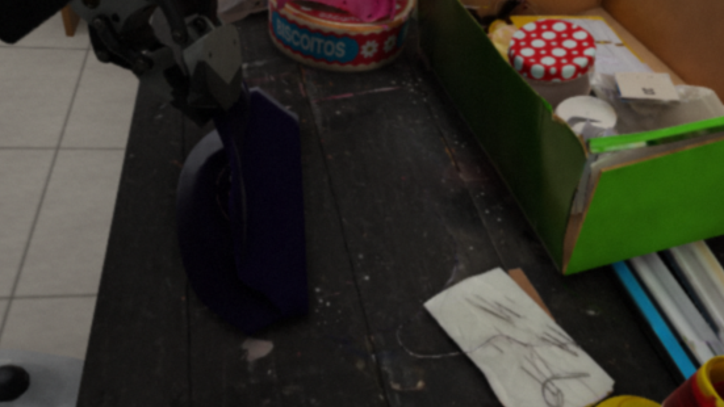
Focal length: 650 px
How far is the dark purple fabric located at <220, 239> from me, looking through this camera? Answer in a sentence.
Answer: The distance from the camera to the dark purple fabric located at <220, 239> is 0.422 m.
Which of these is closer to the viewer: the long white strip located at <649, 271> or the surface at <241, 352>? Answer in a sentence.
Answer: Between the long white strip located at <649, 271> and the surface at <241, 352>, the one more in the foreground is the surface at <241, 352>.
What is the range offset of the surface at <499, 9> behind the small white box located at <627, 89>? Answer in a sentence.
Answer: Behind the small white box located at <627, 89>, at a greater camera distance, sits the surface at <499, 9>, by 0.215 m.
